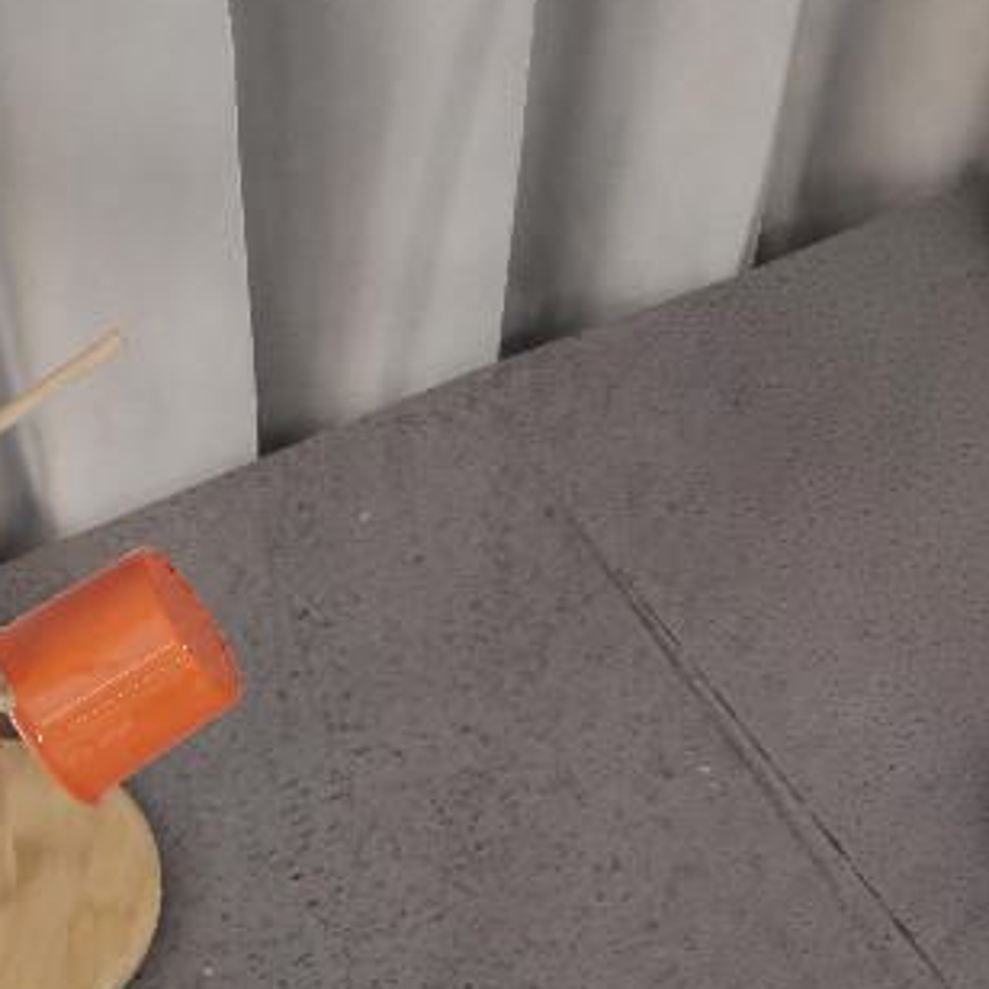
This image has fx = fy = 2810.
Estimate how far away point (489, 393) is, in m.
1.240
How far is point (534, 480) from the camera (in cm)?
121.1
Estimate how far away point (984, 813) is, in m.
1.111
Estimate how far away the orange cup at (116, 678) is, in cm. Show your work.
Real size ≈ 6.6 cm
Edge pixels: (61, 594), (165, 751)
Size in the image = √((165 − 61)² + (751 − 594)²) = 188 px
Distance = focal length × real size ÷ size in the image = 2810 × 6.6 ÷ 188 = 98.6 cm
